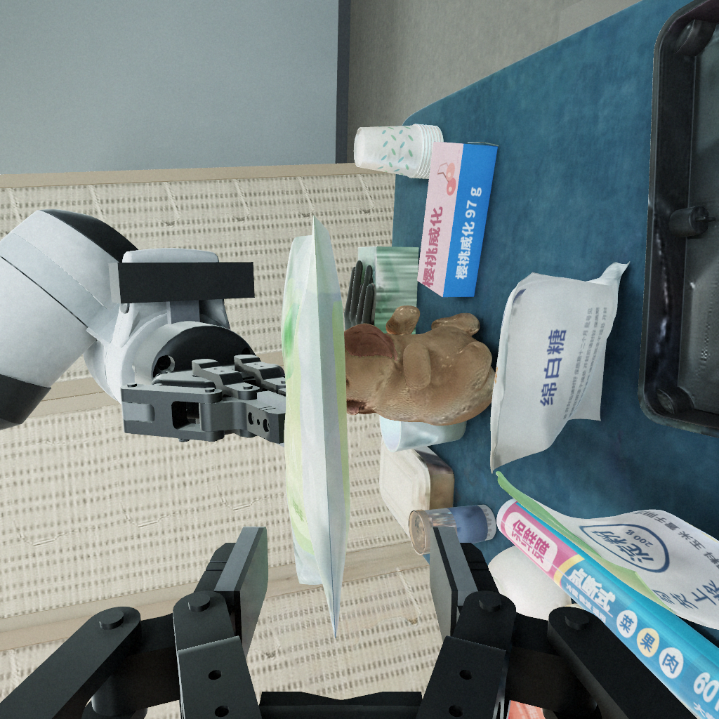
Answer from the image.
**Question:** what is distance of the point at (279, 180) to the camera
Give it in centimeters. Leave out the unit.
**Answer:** 130.2

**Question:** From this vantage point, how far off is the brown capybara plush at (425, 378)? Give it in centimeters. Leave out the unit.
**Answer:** 59.8

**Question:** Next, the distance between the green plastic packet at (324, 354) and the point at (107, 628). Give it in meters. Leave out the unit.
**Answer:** 0.094

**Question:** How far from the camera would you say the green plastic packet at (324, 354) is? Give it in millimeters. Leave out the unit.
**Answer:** 178

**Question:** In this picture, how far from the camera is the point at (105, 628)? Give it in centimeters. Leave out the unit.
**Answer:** 12.2

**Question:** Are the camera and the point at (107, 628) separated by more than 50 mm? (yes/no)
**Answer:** Yes

